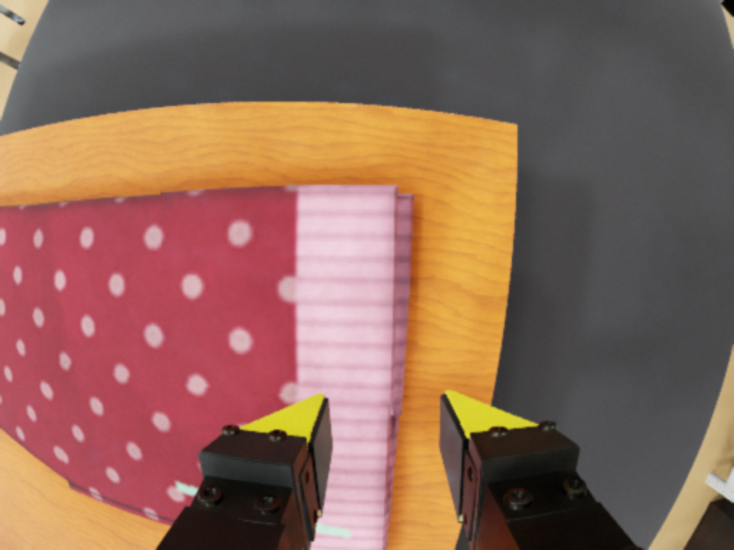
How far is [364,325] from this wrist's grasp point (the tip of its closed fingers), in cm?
3.3

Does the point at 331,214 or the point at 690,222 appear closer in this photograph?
the point at 331,214

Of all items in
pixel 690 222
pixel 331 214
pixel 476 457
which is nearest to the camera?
pixel 476 457

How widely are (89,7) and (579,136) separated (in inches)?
16.00

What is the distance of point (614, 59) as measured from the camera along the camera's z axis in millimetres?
189

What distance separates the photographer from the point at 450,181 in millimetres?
122

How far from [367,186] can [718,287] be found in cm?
29.0

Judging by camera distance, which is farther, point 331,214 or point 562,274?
point 562,274

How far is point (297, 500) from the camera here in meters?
0.061

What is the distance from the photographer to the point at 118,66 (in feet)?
0.651

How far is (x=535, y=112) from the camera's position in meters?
0.194

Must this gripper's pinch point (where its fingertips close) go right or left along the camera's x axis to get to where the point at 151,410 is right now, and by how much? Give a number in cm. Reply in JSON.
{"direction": "left", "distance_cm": 9.0}

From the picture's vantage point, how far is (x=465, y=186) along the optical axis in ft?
0.401

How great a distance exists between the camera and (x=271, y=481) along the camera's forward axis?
6.1 centimetres

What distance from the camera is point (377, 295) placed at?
11.6 centimetres

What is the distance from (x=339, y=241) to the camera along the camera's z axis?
0.116 m

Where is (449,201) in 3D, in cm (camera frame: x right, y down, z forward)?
(2.8, -2.5, 12.3)

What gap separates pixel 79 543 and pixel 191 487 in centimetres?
14.0

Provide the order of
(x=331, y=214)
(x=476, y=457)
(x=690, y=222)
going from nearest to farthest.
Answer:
(x=476, y=457)
(x=331, y=214)
(x=690, y=222)

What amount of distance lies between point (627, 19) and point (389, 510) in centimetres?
35.8

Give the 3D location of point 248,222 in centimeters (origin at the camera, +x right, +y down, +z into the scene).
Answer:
(-3.9, -1.7, 11.6)

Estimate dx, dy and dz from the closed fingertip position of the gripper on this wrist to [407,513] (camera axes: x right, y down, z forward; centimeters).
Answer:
(1.1, 5.3, 2.6)

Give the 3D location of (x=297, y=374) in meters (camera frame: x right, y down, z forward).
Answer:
(-0.023, 0.033, 0.118)

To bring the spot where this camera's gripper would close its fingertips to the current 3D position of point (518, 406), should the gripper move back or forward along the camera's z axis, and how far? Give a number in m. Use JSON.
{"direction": "forward", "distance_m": 0.099}

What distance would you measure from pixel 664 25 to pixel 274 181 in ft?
1.113

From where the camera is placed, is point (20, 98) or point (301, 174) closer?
point (301, 174)
